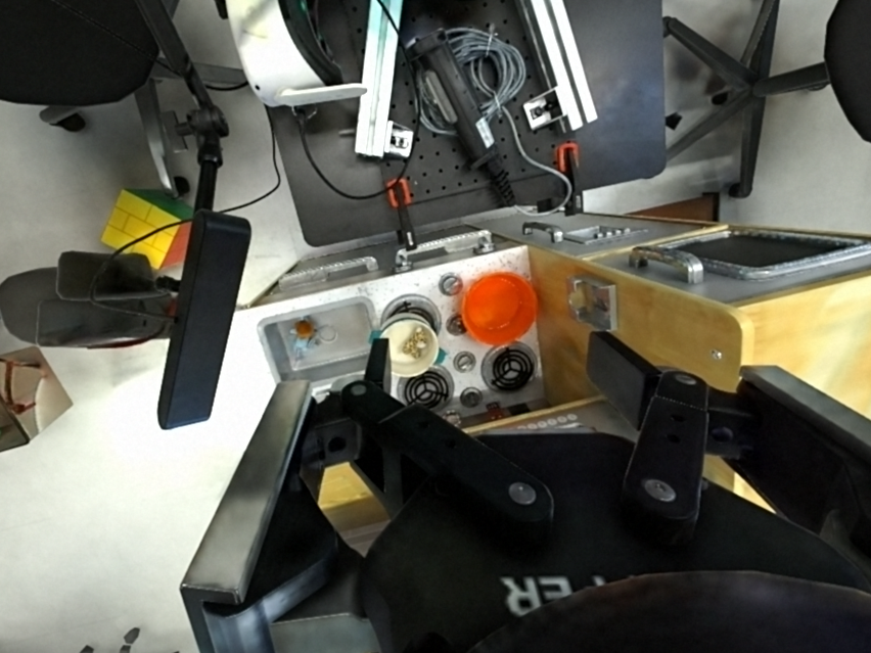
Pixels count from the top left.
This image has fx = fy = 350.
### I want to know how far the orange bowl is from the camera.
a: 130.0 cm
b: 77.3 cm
b: 77.3 cm

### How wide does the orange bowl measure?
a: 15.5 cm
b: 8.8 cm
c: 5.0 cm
a: 15.5 cm

